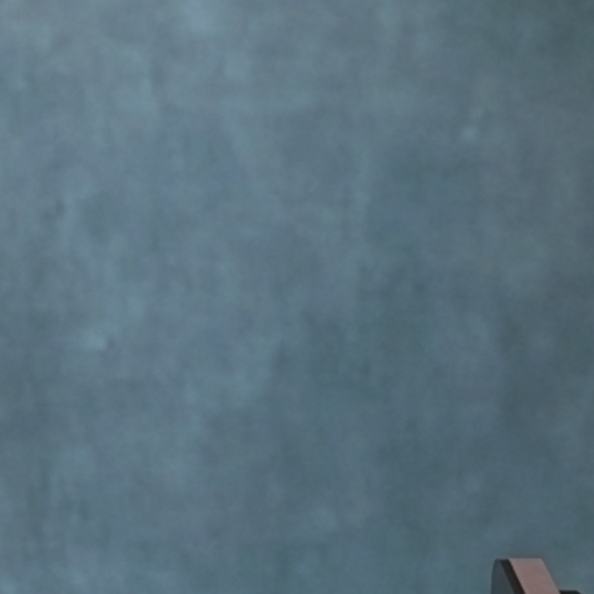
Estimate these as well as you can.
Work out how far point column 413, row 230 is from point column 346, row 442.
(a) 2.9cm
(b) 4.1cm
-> b
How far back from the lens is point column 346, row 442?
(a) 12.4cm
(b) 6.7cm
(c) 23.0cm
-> c
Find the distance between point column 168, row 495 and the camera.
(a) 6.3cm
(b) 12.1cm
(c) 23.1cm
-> c
